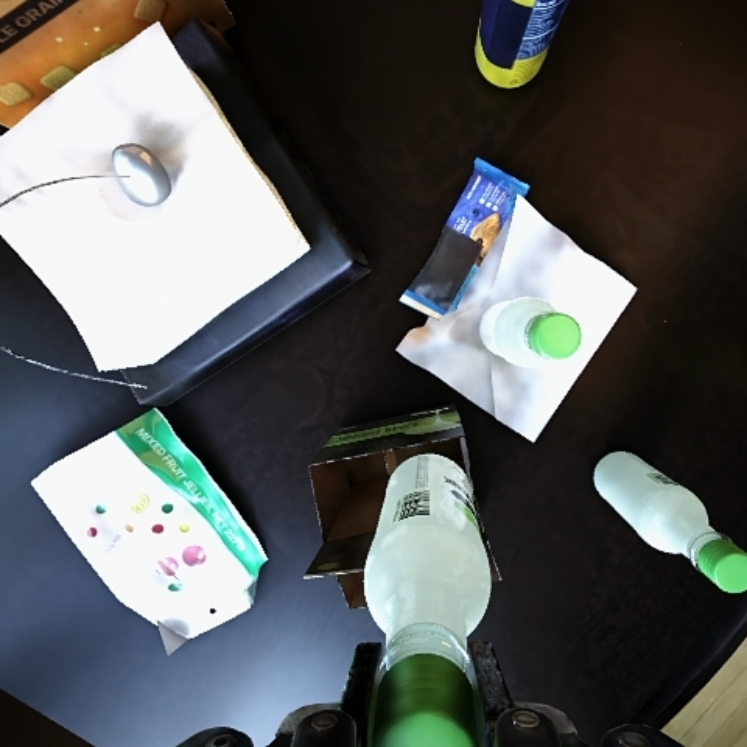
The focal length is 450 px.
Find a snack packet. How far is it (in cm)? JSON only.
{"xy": [439, 277], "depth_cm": 39.2}
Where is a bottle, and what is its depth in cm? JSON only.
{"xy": [417, 554], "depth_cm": 15.8}
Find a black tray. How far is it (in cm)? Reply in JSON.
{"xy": [252, 318], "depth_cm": 37.9}
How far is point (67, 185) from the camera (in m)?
0.310
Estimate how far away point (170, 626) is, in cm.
44.1
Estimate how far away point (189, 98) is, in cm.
31.5
